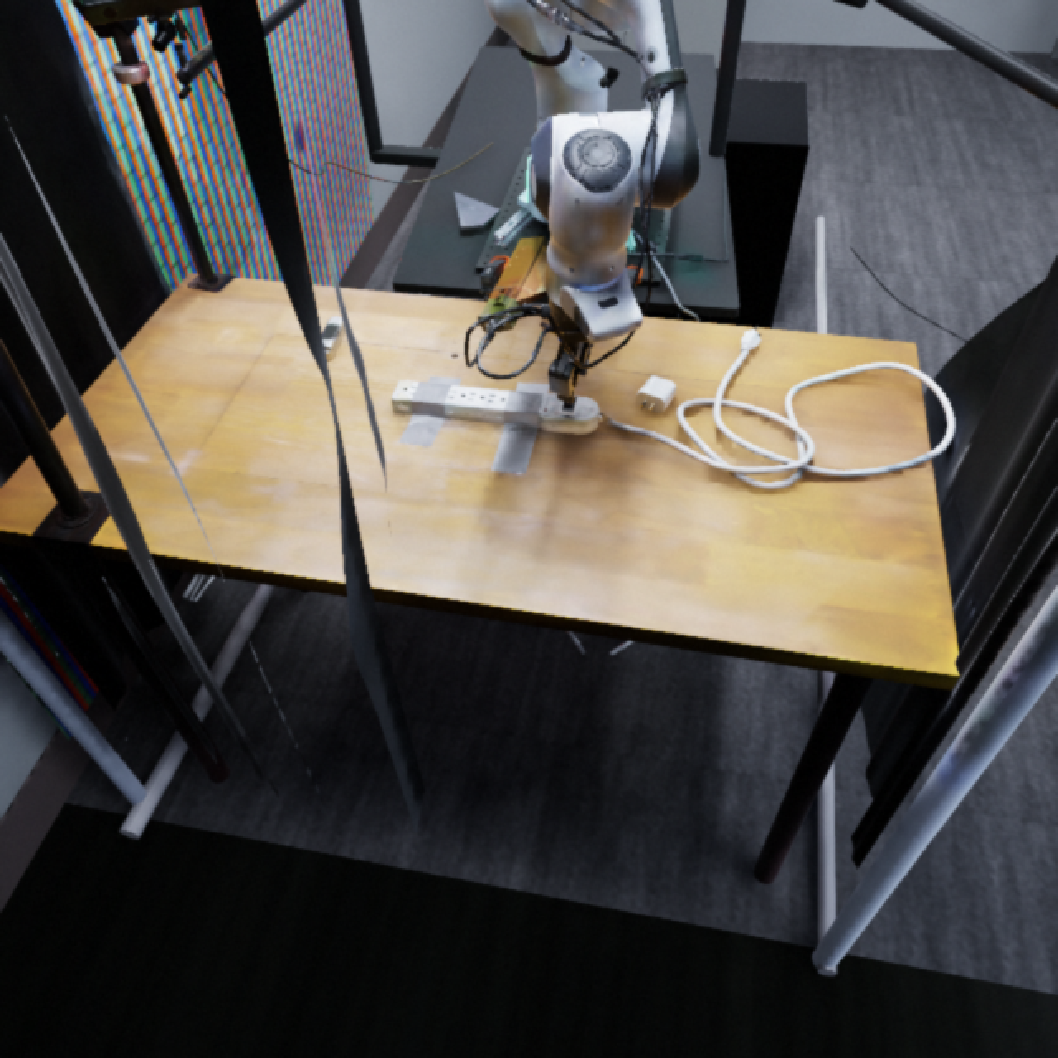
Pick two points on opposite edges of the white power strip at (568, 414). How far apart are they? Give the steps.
True size ≈ 8.8 cm
Edge pixels: (538, 411), (603, 418)
Size in pixels = √((603 - 538)² + (418 - 411)²) = 65 px
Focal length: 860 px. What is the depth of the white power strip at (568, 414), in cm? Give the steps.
Depth = focal length × true size / size in pixels = 860 × 8.8 / 65 = 116.4 cm
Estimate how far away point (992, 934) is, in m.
1.439
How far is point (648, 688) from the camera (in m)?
1.775
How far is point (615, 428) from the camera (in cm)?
118.9
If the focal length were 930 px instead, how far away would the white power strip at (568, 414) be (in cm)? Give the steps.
Depth = focal length × true size / size in pixels = 930 × 8.8 / 65 = 125.9 cm
